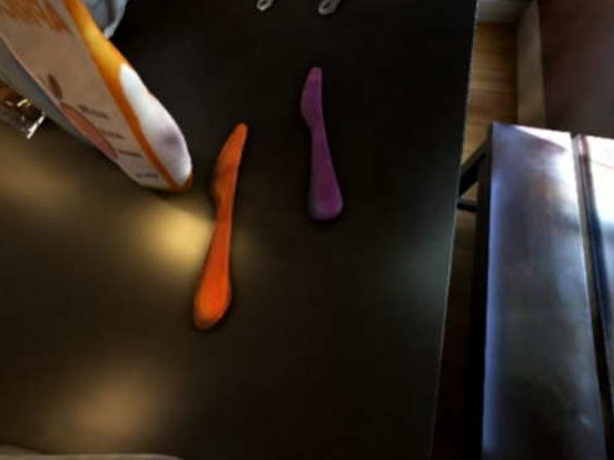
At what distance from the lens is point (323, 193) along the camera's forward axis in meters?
0.197

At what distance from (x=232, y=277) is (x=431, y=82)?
259mm

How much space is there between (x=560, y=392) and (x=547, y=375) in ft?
0.078

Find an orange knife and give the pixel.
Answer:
[216, 272]

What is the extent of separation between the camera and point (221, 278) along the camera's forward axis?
170 millimetres

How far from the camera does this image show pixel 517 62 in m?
1.363

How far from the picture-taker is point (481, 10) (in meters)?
1.456

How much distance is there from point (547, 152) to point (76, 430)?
0.859 m

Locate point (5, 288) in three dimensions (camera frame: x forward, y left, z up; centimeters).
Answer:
(17.0, 24.5, -4.7)

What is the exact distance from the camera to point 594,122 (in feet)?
2.758

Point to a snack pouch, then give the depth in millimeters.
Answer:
(56, 36), 95 millimeters

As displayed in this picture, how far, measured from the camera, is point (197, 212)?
196 mm

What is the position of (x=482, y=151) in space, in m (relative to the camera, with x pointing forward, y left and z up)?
(0.669, -0.429, 0.199)

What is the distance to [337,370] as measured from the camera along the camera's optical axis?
0.154 meters

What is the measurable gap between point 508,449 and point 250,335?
46.9cm

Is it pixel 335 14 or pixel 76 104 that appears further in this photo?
pixel 335 14

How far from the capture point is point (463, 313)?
0.892 m

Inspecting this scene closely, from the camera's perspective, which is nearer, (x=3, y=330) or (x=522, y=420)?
(x=3, y=330)

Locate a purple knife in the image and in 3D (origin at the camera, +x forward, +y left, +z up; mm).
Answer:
(331, 198), at (195, -15, 25)
